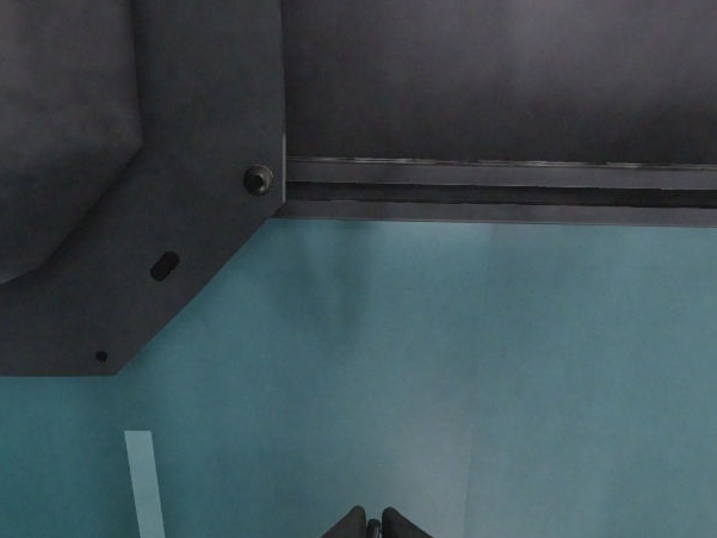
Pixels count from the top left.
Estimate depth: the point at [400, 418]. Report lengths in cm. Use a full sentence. Looking through the camera, the point at [400, 418] is about 20.6 centimetres away.
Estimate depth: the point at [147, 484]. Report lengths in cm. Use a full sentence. Looking through the camera, the point at [147, 484] is about 21.7 centimetres away.
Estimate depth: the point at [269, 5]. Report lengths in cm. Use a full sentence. Looking through the camera, the point at [269, 5] is about 12.5 centimetres away.
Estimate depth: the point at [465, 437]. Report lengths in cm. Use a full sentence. Looking through the camera, the point at [465, 437] is about 20.8 centimetres away.
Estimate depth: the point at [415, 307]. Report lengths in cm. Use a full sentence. Looking through the camera, the point at [415, 307] is about 19.0 centimetres away.
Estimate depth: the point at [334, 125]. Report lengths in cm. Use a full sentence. Looking through the camera, the point at [334, 125] is about 17.6 centimetres away.
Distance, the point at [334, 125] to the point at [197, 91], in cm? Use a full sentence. A straight line from the point at [334, 125] to the point at [197, 91] would be 5.7 centimetres long.
